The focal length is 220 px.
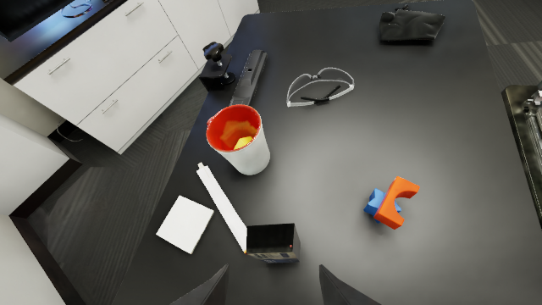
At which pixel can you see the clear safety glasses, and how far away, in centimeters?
(330, 71), 46.7 centimeters

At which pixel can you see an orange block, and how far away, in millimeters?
(395, 221), 269 millimeters

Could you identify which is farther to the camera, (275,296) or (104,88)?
(104,88)

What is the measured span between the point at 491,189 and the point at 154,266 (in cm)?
54.8

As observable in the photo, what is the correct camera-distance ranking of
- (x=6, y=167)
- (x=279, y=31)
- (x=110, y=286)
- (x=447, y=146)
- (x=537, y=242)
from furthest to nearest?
(x=6, y=167) → (x=110, y=286) → (x=279, y=31) → (x=447, y=146) → (x=537, y=242)

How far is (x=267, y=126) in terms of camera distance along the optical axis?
464mm

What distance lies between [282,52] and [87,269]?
1595 millimetres

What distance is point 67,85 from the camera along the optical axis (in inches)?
48.04

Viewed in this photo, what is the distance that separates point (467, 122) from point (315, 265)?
360mm

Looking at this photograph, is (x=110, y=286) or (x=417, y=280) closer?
(x=417, y=280)

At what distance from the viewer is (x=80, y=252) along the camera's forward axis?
1319mm

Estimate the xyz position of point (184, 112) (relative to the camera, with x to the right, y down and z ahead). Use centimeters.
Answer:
(-69.0, -32.0, 173.5)

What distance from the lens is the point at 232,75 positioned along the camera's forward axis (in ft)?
1.813

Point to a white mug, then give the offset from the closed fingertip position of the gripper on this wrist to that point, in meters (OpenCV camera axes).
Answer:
(227, 137), offset (-0.082, -0.124, 0.221)

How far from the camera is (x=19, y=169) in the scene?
1371mm

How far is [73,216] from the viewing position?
4.773ft

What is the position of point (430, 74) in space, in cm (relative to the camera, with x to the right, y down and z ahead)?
(32.5, -15.8, 44.4)

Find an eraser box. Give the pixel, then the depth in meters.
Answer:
(280,236), 0.233 meters

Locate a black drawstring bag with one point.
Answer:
(414, 30)

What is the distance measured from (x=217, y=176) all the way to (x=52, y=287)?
4.586 ft

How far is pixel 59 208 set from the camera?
4.938 feet

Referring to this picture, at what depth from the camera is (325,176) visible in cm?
38.7
